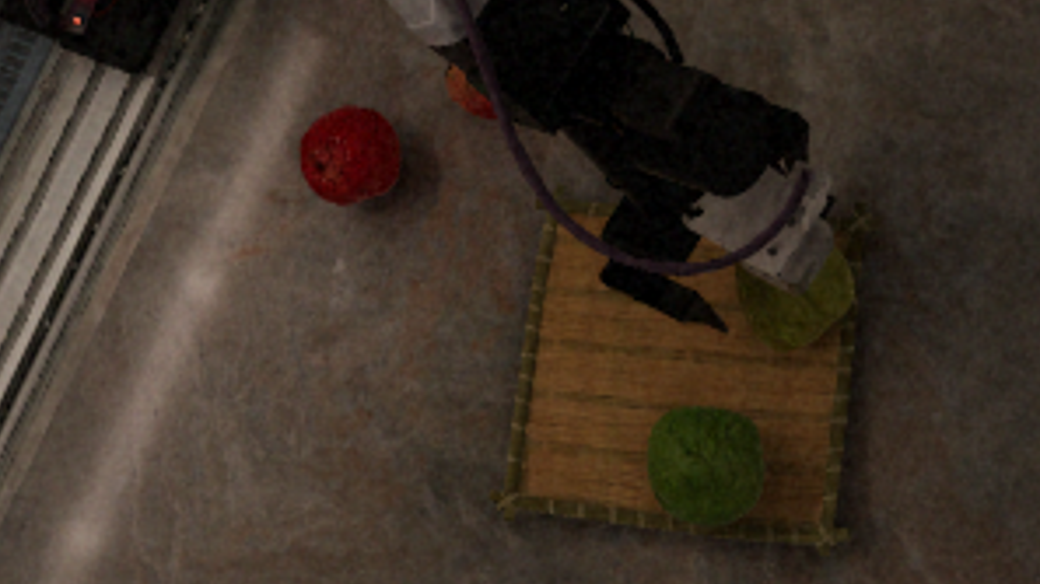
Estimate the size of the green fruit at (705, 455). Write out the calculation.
Actual size: about 7.1 cm
Opposite edges: (705, 406), (705, 524)
Apparent size = 524 - 406 = 118 px
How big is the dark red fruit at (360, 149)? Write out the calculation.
Actual size: about 6.9 cm
Opposite edges: (301, 172), (398, 136)
Apparent size = sqrt((398 - 301)^2 + (172 - 136)^2) = 103 px
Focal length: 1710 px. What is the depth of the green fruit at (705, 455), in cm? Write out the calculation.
Distance = focal length * actual size / apparent size = 1710 * 7.1 / 118 = 102.9 cm
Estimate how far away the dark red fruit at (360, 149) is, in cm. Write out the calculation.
Distance = focal length * actual size / apparent size = 1710 * 6.9 / 103 = 114.6 cm
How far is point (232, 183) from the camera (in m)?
1.208
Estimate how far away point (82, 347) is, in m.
1.213
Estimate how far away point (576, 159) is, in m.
1.159
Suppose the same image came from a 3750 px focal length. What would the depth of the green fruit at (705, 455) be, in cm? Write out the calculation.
Distance = focal length * actual size / apparent size = 3750 * 7.1 / 118 = 225.6 cm
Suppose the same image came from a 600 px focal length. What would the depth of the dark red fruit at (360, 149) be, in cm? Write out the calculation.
Distance = focal length * actual size / apparent size = 600 * 6.9 / 103 = 40.2 cm
